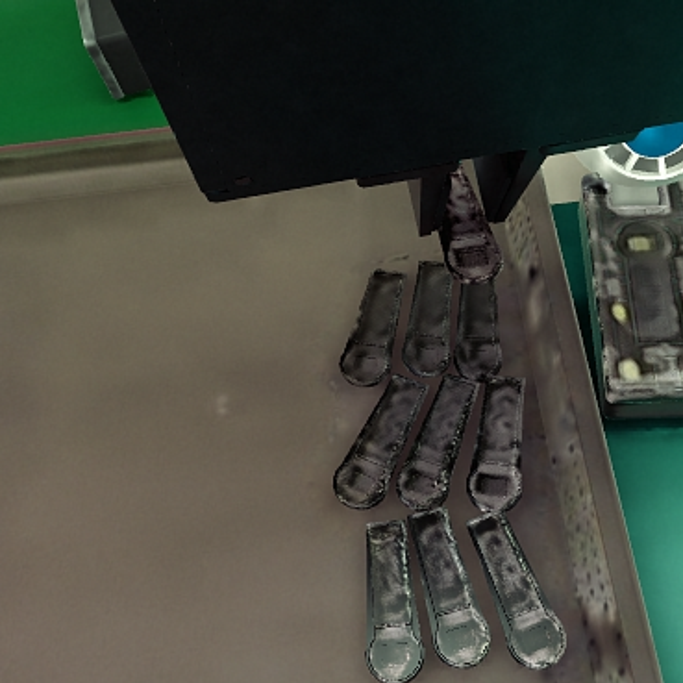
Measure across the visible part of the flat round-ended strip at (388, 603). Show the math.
Actual span ≈ 1.7 cm
Endpoints: (366, 603), (416, 603)
Span in the image = 416 − 366 = 50 px
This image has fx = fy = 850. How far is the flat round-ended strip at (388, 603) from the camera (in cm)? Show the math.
Distance = focal length × actual span ÷ span in the image = 850 × 1.7 ÷ 50 = 28.9 cm
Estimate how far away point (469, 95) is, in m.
0.17
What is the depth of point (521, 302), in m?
0.35
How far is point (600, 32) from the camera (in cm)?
16.1
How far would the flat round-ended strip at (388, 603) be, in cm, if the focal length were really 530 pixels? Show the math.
Distance = focal length × actual span ÷ span in the image = 530 × 1.7 ÷ 50 = 18.0 cm
